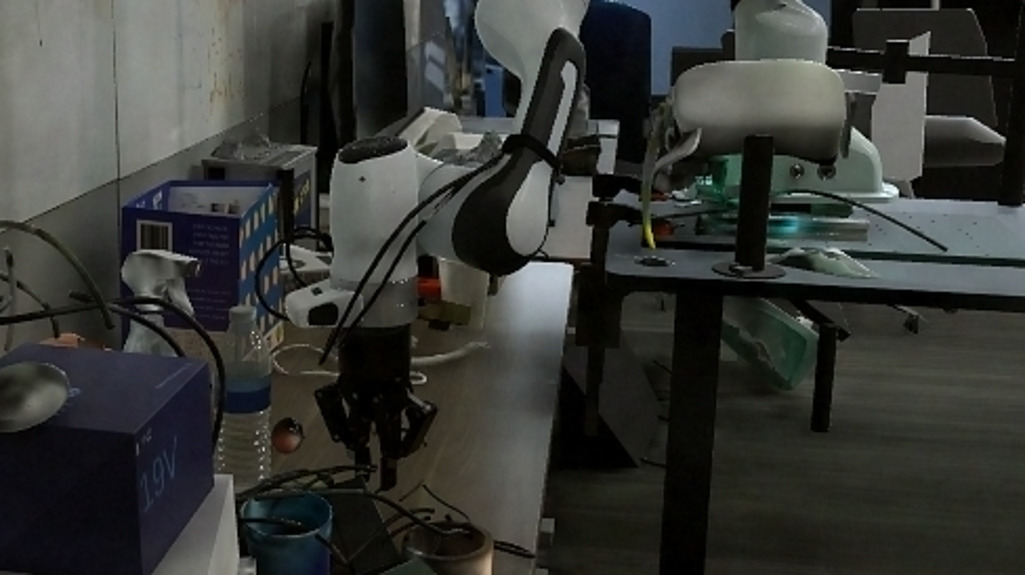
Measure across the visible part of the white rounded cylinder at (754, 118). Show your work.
Actual size ≈ 24.8 cm
Opposite edges: (643, 172), (841, 78)
Size in pixels = √((841 − 643)² + (172 − 78)²) = 219 px
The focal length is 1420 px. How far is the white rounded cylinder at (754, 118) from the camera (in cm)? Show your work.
Distance from the camera = focal length × actual size / size in pixels = 1420 × 24.8 / 219 = 160.8 cm
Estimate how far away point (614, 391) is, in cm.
321.9
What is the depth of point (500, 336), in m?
2.087
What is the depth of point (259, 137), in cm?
251.2
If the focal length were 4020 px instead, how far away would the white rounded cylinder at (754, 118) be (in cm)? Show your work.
Distance from the camera = focal length × actual size / size in pixels = 4020 × 24.8 / 219 = 455.2 cm
